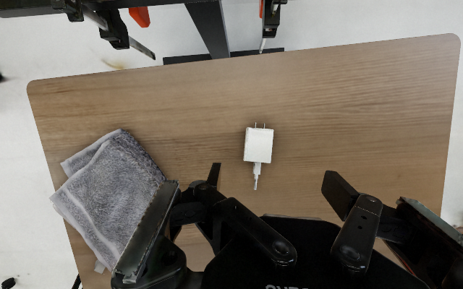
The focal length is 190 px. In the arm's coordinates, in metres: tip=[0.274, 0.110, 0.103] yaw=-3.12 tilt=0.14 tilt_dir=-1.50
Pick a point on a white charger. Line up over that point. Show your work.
White charger: at (255, 137)
Where the gripper would land: (258, 148)
Gap right in the image ≈ -0.005 m
Gap up in the image ≈ 0.015 m
Image right, in the arm's axes = (cos(yaw), sin(yaw)) = (cos(-3.12), sin(-3.12)) = (-1.000, -0.022)
Image up, in the arm's axes = (-sin(yaw), cos(yaw)) = (0.022, -1.000)
Move = gap right × image right + gap up × image up = -0.005 × (-1.000, -0.022) + 0.015 × (0.022, -1.000) = (0.005, -0.015) m
Target = tip + move = (0.274, 0.110) + (0.005, -0.015) = (0.279, 0.095) m
Distance to move = √(0.005² + (-0.015)²) = 0.016 m
Lined up before the move (within 0.02 m)? 0.016 < 0.02, so yes
